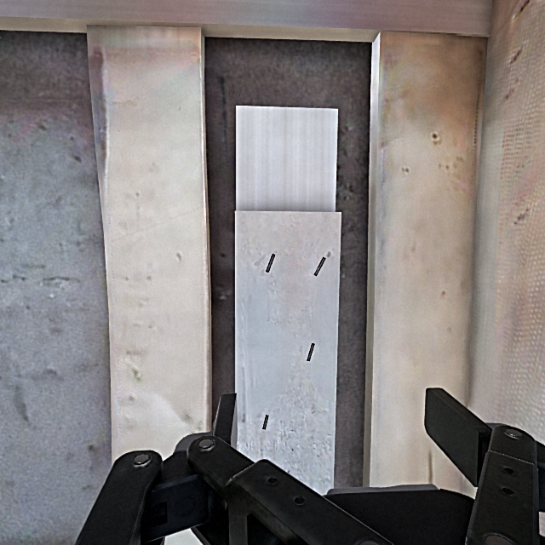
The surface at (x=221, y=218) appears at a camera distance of 29.8 centimetres.
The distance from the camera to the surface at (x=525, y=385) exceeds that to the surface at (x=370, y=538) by 16.0 centimetres.
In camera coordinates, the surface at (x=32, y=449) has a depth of 30.7 centimetres.
